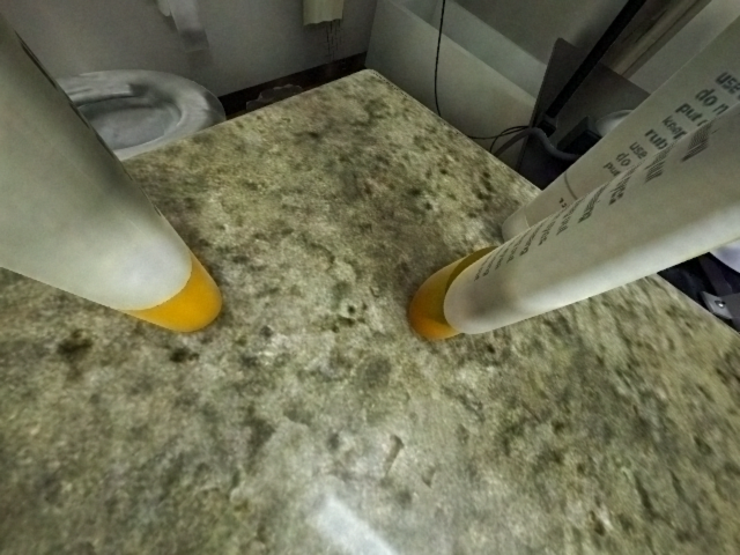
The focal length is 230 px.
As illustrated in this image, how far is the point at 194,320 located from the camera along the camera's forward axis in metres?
0.072

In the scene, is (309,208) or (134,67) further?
(134,67)

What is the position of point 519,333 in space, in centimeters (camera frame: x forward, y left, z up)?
(11.5, -7.5, -2.8)

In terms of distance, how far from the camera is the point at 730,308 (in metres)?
0.351

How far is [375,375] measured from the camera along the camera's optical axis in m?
0.089

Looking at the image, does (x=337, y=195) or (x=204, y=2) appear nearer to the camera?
(x=337, y=195)

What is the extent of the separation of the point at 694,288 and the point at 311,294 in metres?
0.614

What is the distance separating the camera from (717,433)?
12.2 centimetres

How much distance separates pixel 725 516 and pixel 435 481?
0.143 m

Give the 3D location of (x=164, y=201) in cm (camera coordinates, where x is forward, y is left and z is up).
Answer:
(9.7, 8.6, 3.2)

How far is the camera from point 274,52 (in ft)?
4.094

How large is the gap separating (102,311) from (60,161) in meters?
0.075

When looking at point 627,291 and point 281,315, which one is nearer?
point 281,315

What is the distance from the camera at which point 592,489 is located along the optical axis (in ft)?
0.304

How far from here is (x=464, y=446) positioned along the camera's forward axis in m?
0.087

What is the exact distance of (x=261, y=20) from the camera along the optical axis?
3.622 feet

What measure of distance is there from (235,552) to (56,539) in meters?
0.041

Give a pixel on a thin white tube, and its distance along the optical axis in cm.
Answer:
(544, 259), 4.3 cm
